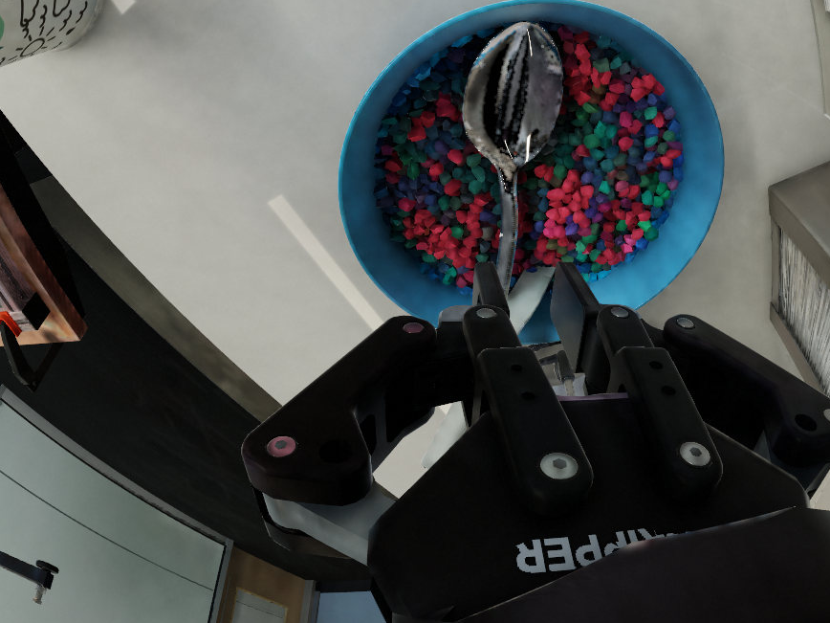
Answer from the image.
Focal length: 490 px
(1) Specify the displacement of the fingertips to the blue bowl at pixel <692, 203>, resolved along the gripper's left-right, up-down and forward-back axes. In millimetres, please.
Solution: right 96, up 19, forward 56
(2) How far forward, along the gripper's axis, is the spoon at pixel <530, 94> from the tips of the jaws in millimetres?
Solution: 60
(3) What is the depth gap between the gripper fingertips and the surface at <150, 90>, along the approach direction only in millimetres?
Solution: 104
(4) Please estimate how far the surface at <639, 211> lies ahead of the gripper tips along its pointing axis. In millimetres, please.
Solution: 67
